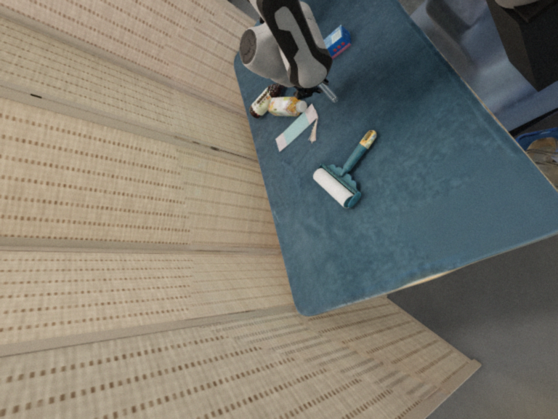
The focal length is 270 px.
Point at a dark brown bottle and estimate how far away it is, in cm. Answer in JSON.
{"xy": [259, 103], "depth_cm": 113.8}
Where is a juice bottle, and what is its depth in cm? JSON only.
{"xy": [276, 107], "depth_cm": 104.8}
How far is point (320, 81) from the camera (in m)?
0.60
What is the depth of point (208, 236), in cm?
129.0
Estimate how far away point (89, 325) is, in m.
0.68
